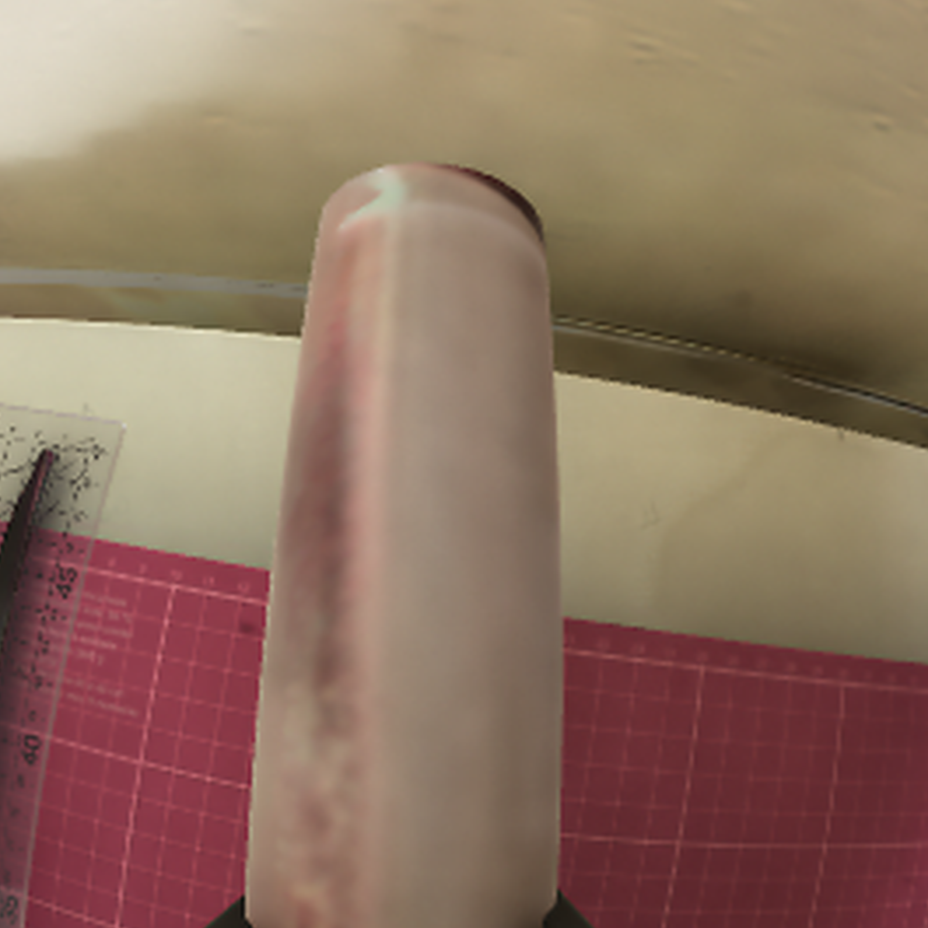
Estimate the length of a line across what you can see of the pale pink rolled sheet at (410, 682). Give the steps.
Actual size ≈ 4.0 cm
Opposite edges: (259, 676), (563, 689)
Size in the image = √((563 - 259)² + (689 - 676)²) = 304 px
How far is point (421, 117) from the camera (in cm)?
18.1
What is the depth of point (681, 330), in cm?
26.4
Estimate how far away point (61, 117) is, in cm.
18.9
